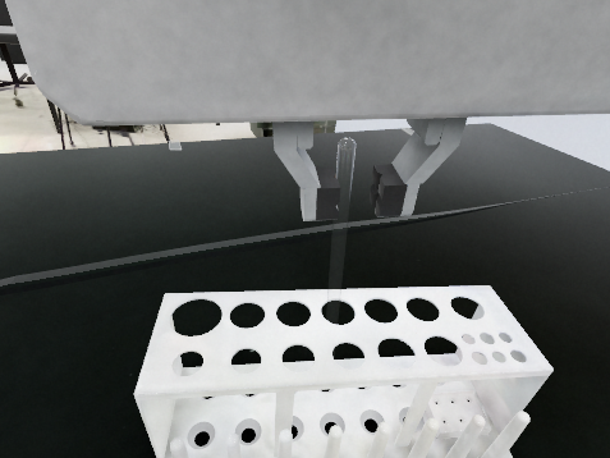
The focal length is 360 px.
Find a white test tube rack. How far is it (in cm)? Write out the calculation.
Position in the image: (495, 371)
Edge pixels: (142, 416), (543, 382)
Span in the image = sqrt((543 - 142)**2 + (416 - 382)**2) = 402 px
Actual span ~ 23.9 cm
Depth = focal length * actual span / span in the image = 360 * 23.9 / 402 = 21.4 cm
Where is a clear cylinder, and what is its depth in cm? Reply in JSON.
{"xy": [339, 238], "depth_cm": 18.2}
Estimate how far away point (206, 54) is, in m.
0.097
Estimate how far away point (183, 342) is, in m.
0.200
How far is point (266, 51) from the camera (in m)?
0.099
